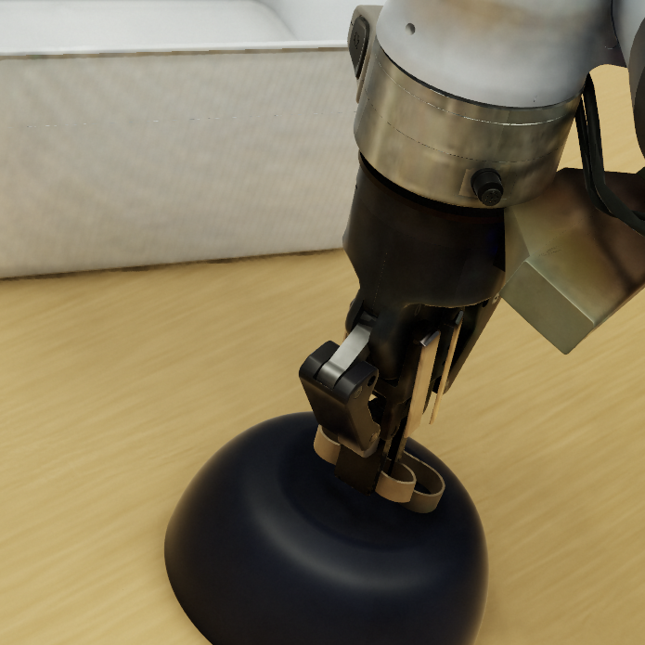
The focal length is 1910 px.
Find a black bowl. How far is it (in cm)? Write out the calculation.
Location: (273, 545)
Endpoints: (169, 518), (487, 600)
Apparent span = √((487 − 169)² + (600 − 518)²) = 328 px
Physical span ≈ 16.3 cm
Depth = focal length × physical span / apparent span = 1910 × 16.3 / 328 = 94.9 cm
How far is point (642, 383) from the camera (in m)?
1.199
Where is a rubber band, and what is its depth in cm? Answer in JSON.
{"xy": [391, 485], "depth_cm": 90.1}
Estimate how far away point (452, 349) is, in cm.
86.2
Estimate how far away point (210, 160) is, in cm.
109.0
